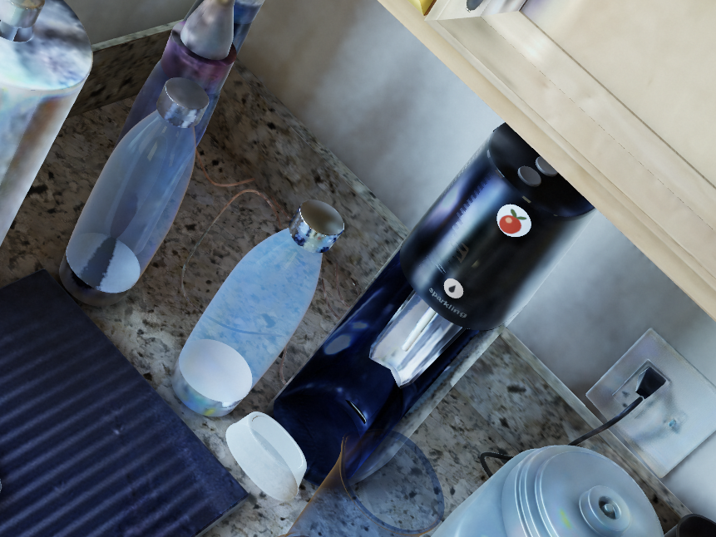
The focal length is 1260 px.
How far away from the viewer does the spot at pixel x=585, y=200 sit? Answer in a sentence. The spot at pixel x=585, y=200 has a depth from the camera of 1.063 meters.
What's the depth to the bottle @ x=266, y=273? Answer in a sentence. Seen from the camera, the bottle @ x=266, y=273 lies at a depth of 1.146 meters.
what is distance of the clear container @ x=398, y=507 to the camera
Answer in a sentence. Measured from the camera, the clear container @ x=398, y=507 is 1.157 meters away.
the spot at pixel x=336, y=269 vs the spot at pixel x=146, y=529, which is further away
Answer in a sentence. Looking at the spot at pixel x=336, y=269 and the spot at pixel x=146, y=529, the one further back is the spot at pixel x=336, y=269.
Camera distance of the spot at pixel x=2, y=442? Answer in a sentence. The spot at pixel x=2, y=442 sits 1.127 meters from the camera.
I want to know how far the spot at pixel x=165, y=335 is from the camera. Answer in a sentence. The spot at pixel x=165, y=335 sits 1.326 meters from the camera.
